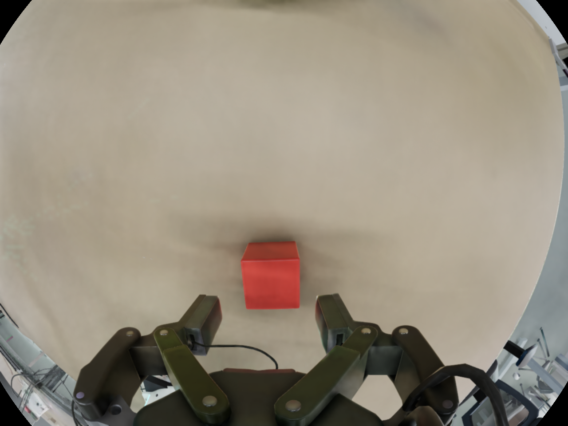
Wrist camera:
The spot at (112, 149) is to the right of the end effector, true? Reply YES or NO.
NO.
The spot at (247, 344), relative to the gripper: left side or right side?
Left.
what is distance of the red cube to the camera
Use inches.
Roughly 7.4 inches.
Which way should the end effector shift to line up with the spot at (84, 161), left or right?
Left.
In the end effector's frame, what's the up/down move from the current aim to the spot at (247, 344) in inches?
4.2 inches down.
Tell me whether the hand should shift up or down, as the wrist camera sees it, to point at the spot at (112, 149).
Up.
